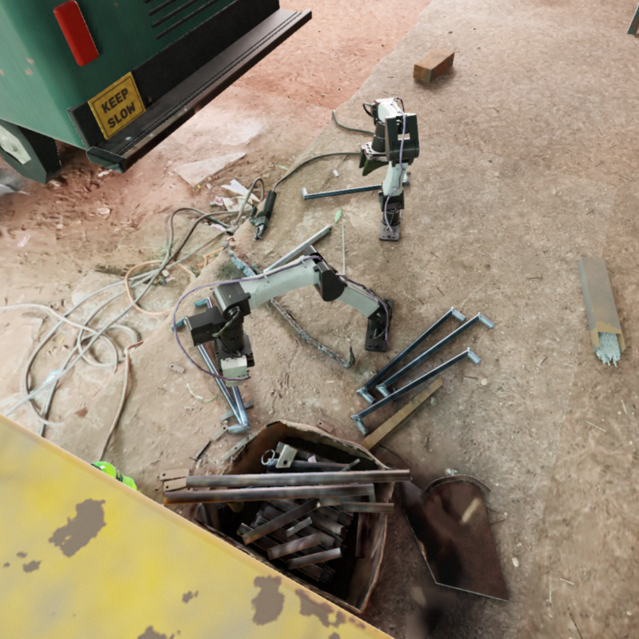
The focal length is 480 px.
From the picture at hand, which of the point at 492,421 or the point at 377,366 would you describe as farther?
the point at 377,366

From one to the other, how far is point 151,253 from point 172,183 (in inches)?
19.44

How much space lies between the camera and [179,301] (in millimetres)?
1077

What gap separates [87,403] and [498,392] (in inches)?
51.68

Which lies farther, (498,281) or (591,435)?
(498,281)

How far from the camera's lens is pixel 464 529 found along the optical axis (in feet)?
3.77

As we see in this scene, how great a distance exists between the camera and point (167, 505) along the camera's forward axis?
4.018 ft

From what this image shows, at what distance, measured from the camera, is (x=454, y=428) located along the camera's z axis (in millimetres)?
1312

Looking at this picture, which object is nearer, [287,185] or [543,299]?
[543,299]

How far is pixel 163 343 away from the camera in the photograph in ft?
4.90

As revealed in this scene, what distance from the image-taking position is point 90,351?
172.0cm

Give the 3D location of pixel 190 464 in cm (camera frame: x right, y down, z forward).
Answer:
(-33.7, 37.7, 127.7)

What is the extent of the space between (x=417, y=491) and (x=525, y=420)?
0.37 metres

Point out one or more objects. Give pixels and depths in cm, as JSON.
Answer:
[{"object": "yellowish-brown strip", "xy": [412, 405], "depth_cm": 134.6}, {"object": "scrap sheet", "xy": [468, 545], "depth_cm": 113.0}]

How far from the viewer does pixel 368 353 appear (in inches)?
57.44

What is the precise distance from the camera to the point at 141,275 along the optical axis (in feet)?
6.14

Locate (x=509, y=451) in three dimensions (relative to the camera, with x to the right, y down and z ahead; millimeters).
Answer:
(504, 349, 1265)

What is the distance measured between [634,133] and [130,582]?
93.90 inches
